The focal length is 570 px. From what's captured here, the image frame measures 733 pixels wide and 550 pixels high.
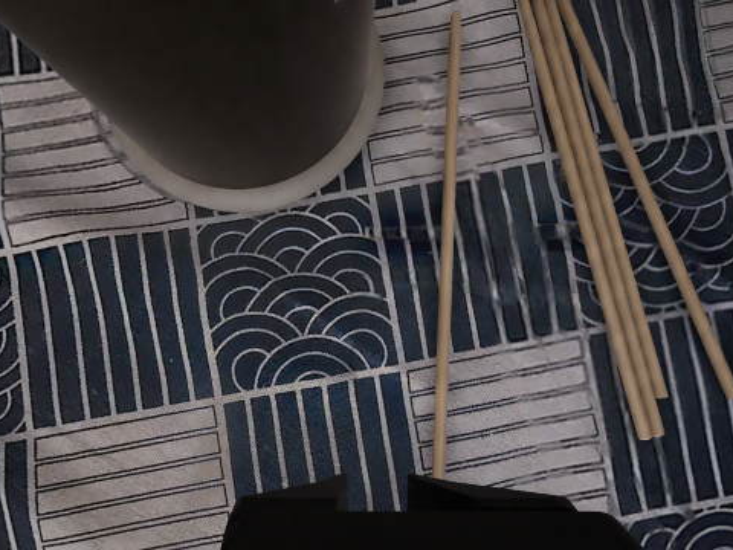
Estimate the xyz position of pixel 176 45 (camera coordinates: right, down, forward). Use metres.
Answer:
(-0.039, -0.047, 0.114)

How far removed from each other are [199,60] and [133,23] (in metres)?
0.019

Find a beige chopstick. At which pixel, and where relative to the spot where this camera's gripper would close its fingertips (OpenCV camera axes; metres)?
[445,254], offset (0.029, -0.077, 0.061)

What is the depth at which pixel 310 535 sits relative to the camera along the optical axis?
0.097m

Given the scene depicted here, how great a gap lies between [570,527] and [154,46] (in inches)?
4.67

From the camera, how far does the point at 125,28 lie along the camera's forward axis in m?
0.106

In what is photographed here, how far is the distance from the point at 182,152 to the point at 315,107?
0.150 ft

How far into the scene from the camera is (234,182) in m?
0.220

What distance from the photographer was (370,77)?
0.239 m

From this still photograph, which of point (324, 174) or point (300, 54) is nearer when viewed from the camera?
point (300, 54)

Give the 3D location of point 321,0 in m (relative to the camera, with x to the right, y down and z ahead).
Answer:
(-0.010, -0.061, 0.127)

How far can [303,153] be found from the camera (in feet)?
0.694

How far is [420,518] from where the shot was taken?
0.101 meters

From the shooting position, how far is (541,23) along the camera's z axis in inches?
9.91

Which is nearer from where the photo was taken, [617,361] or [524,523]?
[524,523]

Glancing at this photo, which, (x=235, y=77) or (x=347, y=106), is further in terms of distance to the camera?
(x=347, y=106)

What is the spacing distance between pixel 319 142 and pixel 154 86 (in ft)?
0.288

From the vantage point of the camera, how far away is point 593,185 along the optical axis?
0.246 m
